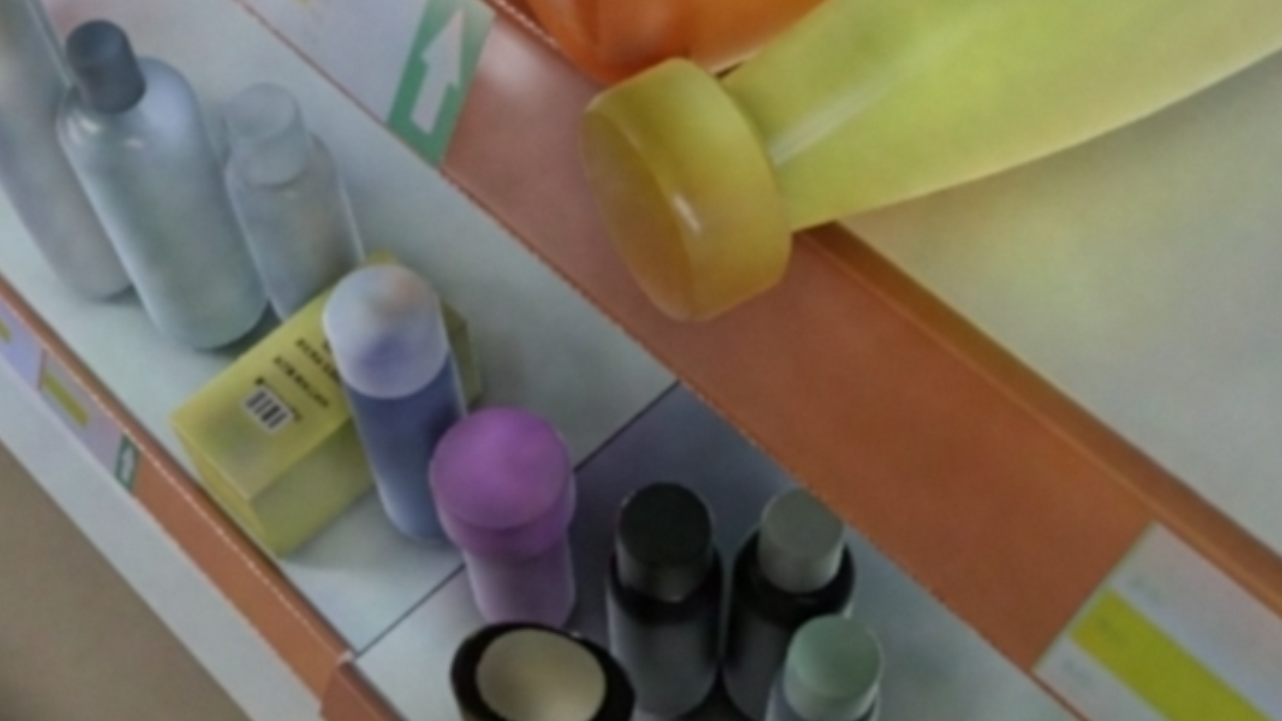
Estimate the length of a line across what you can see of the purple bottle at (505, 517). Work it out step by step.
Actual size ≈ 6.1 cm
Edge pixels: (441, 517), (571, 517)
Size in pixels = 571 - 441 = 130 px
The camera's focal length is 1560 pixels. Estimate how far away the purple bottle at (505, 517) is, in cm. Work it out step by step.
Distance from the camera = focal length * actual size / size in pixels = 1560 * 6.1 / 130 = 73.2 cm
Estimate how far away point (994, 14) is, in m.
0.238
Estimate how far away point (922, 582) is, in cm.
27.9
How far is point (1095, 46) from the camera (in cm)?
24.8
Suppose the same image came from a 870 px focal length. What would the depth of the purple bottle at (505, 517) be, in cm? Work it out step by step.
Distance from the camera = focal length * actual size / size in pixels = 870 * 6.1 / 130 = 40.8 cm
